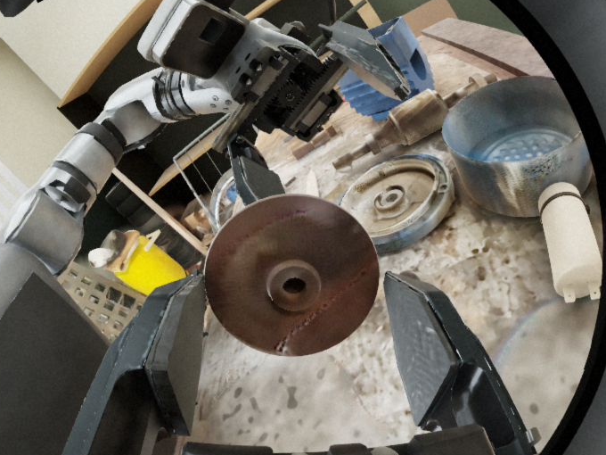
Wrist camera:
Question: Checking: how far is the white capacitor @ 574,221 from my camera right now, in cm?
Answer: Estimated at 11.6 cm.

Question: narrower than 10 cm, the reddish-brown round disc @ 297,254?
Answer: Yes

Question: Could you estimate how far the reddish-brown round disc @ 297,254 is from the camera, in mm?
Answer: I'd say 103 mm.

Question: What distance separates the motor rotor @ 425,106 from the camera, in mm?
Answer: I'd estimate 280 mm.

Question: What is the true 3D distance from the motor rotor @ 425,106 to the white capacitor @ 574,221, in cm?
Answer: Best guess: 21.2 cm.

